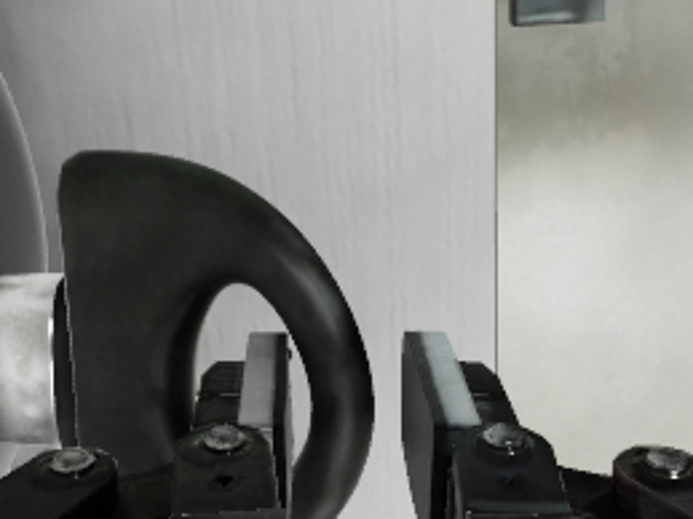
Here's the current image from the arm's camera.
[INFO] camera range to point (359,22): 0.269 m.
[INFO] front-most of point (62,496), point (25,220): Point (62,496).
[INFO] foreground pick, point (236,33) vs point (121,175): Point (121,175).
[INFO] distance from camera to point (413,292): 0.292 m.
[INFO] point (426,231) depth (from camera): 0.287 m.
